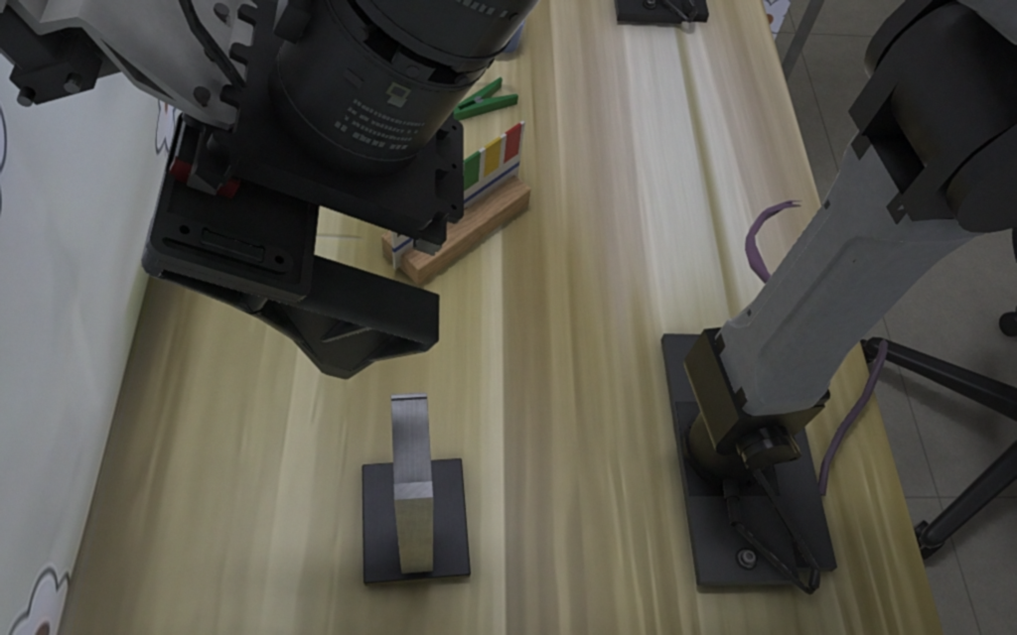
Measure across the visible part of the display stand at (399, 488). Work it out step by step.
Physical span ≈ 7.6 cm
Endpoints: (362, 491), (463, 483)
Span in the image = sqrt((463 - 362)^2 + (491 - 483)^2) = 101 px
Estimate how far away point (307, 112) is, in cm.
27.0
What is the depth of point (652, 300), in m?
0.764
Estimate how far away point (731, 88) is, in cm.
91.7
